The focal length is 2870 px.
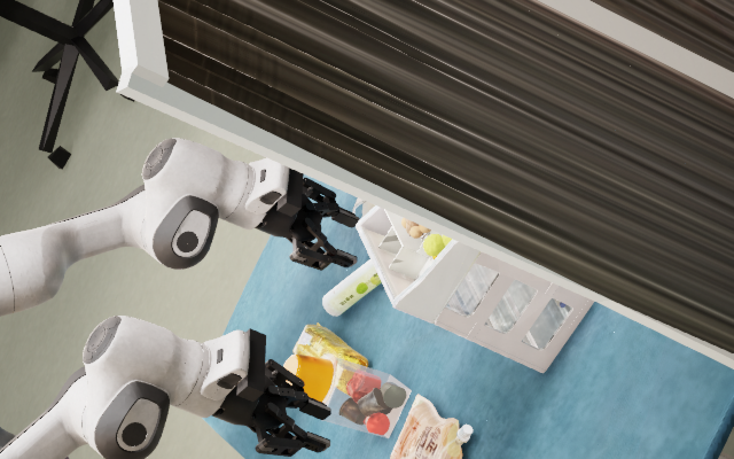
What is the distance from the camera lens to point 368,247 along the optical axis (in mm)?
3826

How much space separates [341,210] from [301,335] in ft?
0.745

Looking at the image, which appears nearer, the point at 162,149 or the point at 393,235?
the point at 393,235

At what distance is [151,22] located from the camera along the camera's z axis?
8.416 feet

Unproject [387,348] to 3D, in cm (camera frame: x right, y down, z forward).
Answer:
(2.9, 17.4, 421.6)

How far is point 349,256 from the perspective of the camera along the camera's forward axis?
13.780 ft

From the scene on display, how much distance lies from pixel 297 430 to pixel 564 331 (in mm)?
381

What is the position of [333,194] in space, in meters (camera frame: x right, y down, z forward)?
(-0.050, -0.052, 4.237)

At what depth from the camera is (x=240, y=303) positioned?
4702 millimetres

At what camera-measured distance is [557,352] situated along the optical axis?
12.475 feet

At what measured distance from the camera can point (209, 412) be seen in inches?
143.59

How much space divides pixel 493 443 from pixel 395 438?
0.882ft

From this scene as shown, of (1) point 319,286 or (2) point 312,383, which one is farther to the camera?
(1) point 319,286

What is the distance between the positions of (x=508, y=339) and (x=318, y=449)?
29.0 centimetres

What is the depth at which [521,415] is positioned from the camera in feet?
12.553

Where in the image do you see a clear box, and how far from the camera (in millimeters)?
(361, 391), 4074 millimeters

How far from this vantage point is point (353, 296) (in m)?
4.319

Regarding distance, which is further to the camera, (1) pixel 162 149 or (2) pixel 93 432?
(1) pixel 162 149
